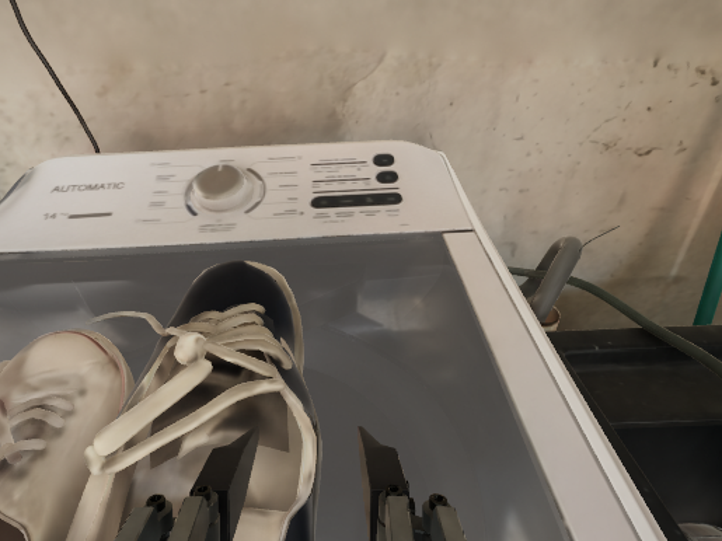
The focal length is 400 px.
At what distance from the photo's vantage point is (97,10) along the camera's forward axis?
0.527m

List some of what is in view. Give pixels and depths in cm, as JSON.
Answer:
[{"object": "teal pole", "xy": [712, 299], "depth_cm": 73.9}, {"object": "silver washer dial", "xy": [230, 189], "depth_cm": 43.2}, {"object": "grey-green hose", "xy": [655, 328], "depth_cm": 52.0}, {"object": "white washing machine", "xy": [146, 180], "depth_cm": 46.4}, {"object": "grey drain hose", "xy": [543, 293], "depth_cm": 55.5}]

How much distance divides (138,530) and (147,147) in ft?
2.210

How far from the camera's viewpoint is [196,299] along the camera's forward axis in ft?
0.911

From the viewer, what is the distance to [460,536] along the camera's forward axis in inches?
4.11

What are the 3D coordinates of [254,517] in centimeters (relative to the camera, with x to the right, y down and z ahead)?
(-5.0, 11.4, 18.7)

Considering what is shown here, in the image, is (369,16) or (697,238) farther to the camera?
(697,238)

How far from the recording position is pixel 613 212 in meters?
0.787

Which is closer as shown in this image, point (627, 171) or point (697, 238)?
point (627, 171)

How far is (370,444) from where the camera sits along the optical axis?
0.164 metres

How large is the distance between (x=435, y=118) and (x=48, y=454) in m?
0.638

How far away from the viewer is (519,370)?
0.977 feet

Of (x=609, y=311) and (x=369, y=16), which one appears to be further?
(x=609, y=311)

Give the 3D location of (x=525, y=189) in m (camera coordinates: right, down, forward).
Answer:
(0.290, -0.146, 0.748)

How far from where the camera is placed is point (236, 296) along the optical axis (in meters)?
0.273

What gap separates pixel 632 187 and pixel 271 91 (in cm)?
65.2

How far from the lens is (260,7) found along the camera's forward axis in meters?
0.547

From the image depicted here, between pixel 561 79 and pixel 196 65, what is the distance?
557 millimetres
